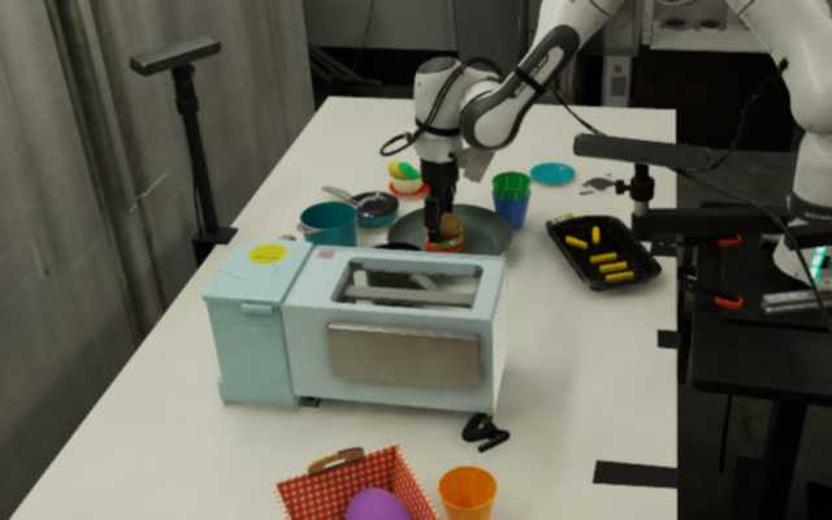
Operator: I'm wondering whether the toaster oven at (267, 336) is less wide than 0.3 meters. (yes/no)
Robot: Yes
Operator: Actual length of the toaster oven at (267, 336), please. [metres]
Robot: Around 0.46 meters
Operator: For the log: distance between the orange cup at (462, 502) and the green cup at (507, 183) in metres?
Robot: Around 0.83 meters
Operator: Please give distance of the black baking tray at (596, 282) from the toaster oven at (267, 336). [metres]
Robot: Around 0.62 meters
